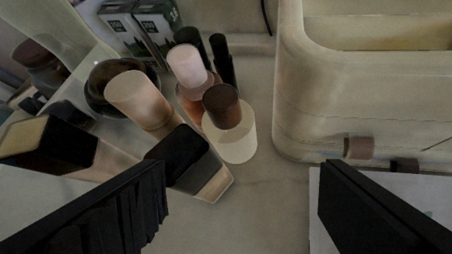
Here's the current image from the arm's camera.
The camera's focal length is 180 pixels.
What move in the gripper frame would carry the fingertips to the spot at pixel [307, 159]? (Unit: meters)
It's 0.07 m right, 0.03 m down and 0.12 m forward in the gripper's frame.
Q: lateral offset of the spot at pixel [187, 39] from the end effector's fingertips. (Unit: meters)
0.06 m left.
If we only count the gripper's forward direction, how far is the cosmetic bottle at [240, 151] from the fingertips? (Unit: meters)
The cosmetic bottle at [240, 151] is 0.10 m ahead.
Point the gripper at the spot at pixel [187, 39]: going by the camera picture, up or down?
Should be up.
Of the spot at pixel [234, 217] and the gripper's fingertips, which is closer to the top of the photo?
The gripper's fingertips are nearer the top of the photo than the spot at pixel [234, 217].
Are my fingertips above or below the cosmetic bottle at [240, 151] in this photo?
In the photo, the fingertips are below the cosmetic bottle at [240, 151].
